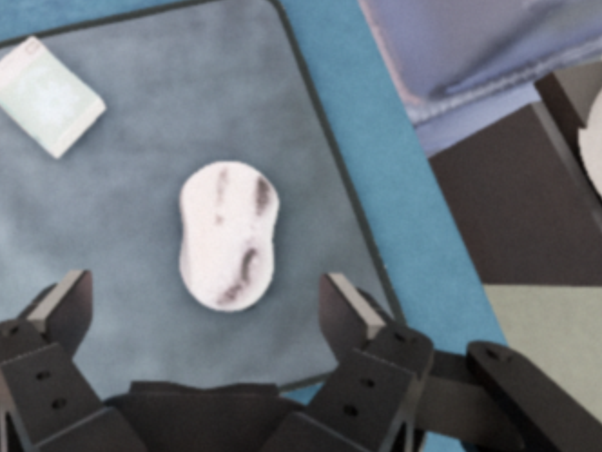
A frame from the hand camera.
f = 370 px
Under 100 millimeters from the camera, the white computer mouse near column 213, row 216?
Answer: no
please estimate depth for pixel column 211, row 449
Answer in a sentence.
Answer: Looking through the camera, pixel column 211, row 449 is about 68 millimeters away.
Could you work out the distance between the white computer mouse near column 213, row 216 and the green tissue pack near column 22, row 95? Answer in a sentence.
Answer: In the real scene, the white computer mouse near column 213, row 216 and the green tissue pack near column 22, row 95 are separated by 165 millimeters, point to point.
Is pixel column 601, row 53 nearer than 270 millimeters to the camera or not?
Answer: no
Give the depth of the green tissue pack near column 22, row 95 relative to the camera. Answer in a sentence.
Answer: The distance from the camera to the green tissue pack near column 22, row 95 is 209 millimeters.
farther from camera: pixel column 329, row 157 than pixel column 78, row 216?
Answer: yes
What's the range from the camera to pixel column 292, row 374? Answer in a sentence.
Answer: Measured from the camera, pixel column 292, row 374 is 255 millimeters away.
